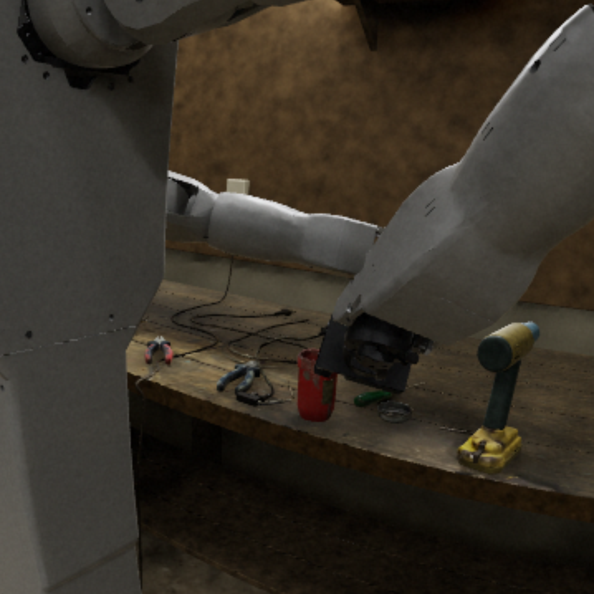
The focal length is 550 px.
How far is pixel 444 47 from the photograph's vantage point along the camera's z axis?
1360 mm

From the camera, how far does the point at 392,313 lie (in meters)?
0.418

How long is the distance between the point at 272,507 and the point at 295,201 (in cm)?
96.3

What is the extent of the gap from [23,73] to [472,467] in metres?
0.753

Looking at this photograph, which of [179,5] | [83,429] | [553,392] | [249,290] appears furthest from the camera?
[249,290]

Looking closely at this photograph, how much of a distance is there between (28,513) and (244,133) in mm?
1461

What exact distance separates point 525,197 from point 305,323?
49.40 inches

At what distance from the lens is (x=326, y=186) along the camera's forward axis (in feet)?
5.301

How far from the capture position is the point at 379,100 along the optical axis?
1.485m

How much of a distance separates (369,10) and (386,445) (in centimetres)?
118.0

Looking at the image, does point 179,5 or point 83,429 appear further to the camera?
point 83,429

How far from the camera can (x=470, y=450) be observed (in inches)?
29.98

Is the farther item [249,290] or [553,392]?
[249,290]

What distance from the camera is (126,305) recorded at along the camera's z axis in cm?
58.3

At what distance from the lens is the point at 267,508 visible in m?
1.620

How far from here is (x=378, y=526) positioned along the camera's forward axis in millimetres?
1541

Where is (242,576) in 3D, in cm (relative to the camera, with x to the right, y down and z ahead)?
(-14.8, 73.5, 130.4)

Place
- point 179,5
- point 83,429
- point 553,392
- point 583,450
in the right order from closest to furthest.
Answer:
point 179,5
point 83,429
point 583,450
point 553,392

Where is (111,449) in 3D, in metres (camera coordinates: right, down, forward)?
(-0.213, 0.179, 0.592)

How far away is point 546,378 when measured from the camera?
1.141 m

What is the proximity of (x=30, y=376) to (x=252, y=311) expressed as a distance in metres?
1.161

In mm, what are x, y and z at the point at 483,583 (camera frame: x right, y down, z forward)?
(478, 774, 1261)

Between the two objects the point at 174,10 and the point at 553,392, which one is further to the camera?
the point at 553,392
